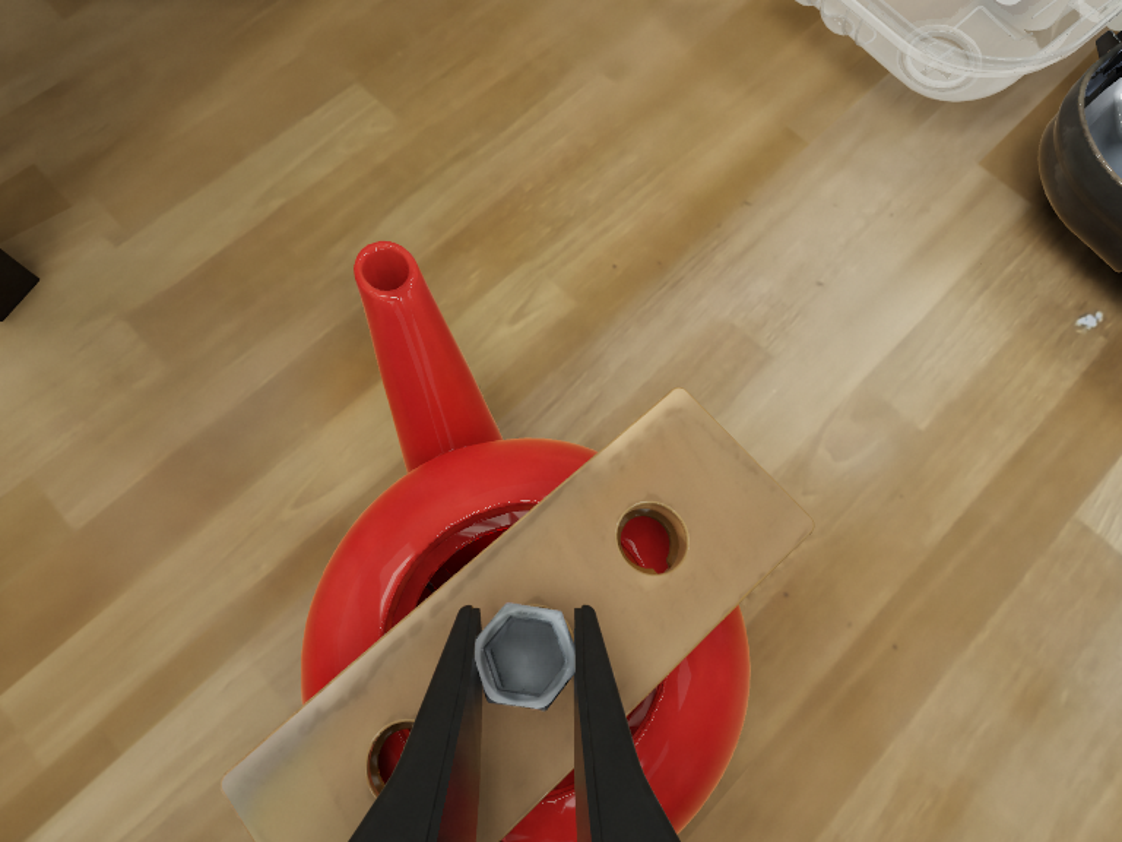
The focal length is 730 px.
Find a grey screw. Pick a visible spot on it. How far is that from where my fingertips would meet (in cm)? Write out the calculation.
Where the fingertips would meet: pixel (533, 631), depth ≈ 11.5 cm
Grey screw: pixel (541, 651), depth ≈ 11.4 cm
Ahead = object depth - fingertip depth = 11.4 - 11.5 = -0.1 cm
Right of the fingertips ≈ 0.1 cm
Down from the fingertips ≈ 0.3 cm
Distance = sqrt(ahead^2 + right^2 + down^2) = sqrt((-0.1)^2 + 0.1^2 + 0.3^2) = 0.3 cm
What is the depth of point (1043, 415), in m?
0.259
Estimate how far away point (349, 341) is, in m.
0.260
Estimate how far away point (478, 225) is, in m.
0.278
